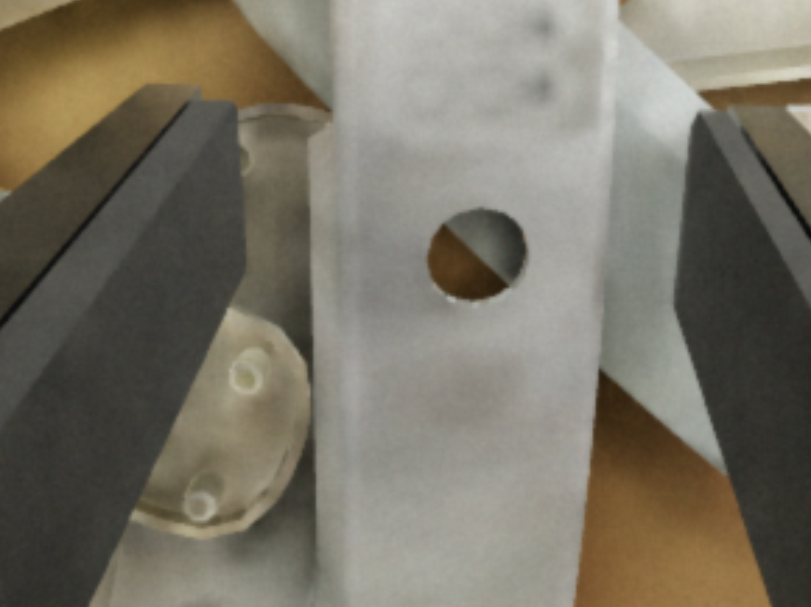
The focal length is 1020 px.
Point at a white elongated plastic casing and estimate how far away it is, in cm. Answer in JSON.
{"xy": [468, 574], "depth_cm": 9.9}
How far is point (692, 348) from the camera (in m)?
0.072
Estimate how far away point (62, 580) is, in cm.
4.6
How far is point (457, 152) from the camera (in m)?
0.084
